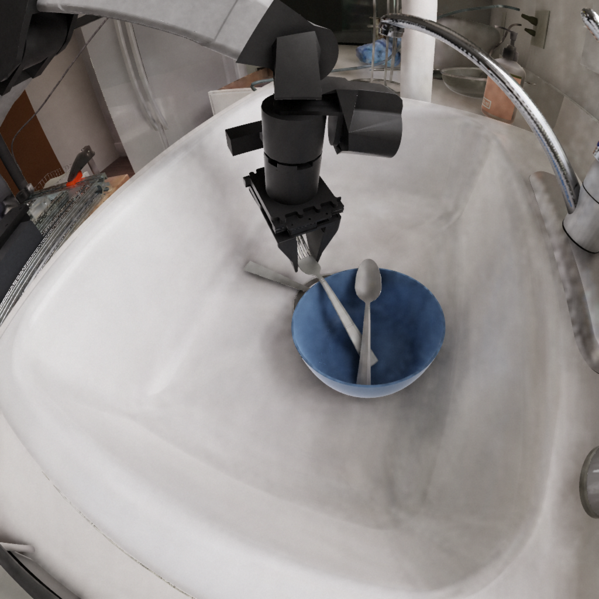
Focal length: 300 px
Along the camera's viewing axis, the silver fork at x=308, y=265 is 14.7 in out.
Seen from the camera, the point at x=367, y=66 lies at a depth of 22.0 in.
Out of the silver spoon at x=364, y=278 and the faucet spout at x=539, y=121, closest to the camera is the faucet spout.
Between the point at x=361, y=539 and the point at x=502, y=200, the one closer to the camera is the point at x=361, y=539.
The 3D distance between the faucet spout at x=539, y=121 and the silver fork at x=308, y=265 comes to 11.8 in.
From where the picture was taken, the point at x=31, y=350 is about 7.0 in away.
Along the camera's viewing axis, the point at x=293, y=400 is 13.4 in out.
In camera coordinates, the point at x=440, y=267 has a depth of 16.8 in.
